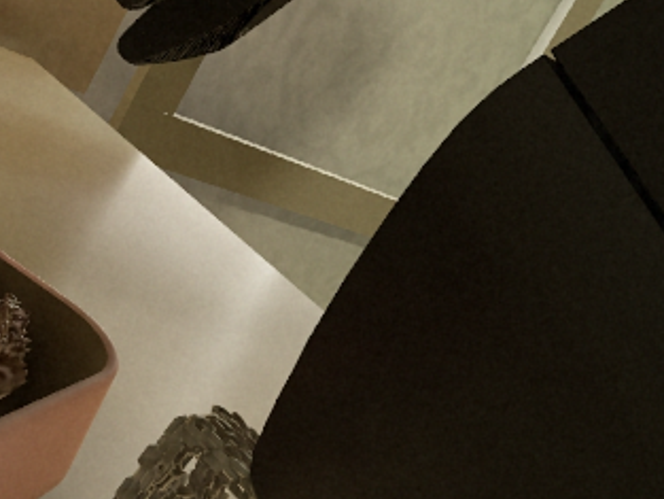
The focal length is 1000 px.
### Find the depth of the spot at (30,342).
I'd say 21.2 centimetres.

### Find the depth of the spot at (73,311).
I'd say 20.9 centimetres.

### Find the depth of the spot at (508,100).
I'd say 6.4 centimetres.

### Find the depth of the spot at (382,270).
I'd say 7.4 centimetres.

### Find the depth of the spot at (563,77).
I'd say 6.3 centimetres.

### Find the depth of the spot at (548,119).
I'd say 6.3 centimetres.

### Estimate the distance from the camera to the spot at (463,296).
Depth: 6.7 centimetres.

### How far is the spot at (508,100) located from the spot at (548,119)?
Best guess: 0.3 centimetres.

